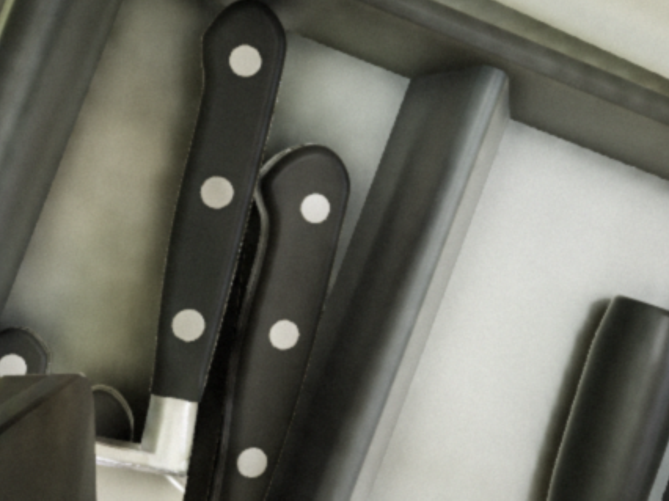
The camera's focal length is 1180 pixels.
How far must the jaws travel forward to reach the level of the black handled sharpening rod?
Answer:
18.8 cm
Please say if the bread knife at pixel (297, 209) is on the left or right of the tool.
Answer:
Left
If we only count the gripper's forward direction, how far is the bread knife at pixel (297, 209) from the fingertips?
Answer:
18.4 cm
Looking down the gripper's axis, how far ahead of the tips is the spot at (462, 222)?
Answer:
19.3 cm
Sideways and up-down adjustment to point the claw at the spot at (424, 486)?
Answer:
Left 0.8 cm, then down 7.3 cm
